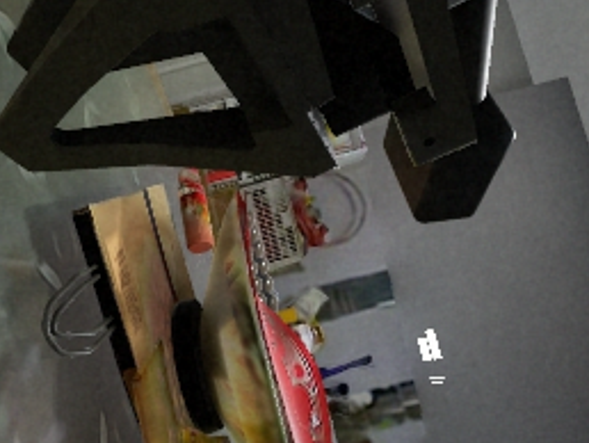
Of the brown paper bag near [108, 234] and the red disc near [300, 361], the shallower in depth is the brown paper bag.
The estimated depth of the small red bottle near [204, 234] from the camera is 28 inches.
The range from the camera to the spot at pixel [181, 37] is 6 inches.
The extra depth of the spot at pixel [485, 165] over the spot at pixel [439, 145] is 2 inches.
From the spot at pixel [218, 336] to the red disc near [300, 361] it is 9 inches.
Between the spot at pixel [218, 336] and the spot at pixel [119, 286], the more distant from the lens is the spot at pixel [218, 336].
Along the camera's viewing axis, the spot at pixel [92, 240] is 14 inches out.
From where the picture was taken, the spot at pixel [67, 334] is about 11 inches away.
